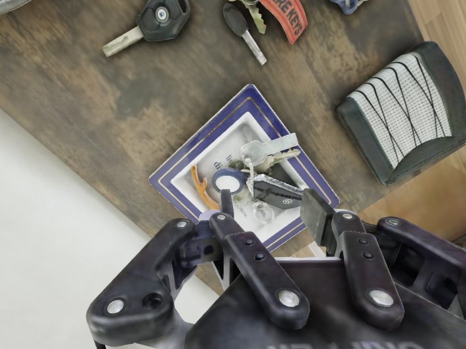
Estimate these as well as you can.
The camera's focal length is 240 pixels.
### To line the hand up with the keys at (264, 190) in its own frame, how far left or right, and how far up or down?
Right 1.5 centimeters / down 2.7 centimeters

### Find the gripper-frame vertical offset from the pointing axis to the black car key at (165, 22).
Up 12.1 centimeters

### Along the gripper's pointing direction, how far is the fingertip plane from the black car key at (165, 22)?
~10.5 centimeters

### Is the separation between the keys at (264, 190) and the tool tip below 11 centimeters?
Yes

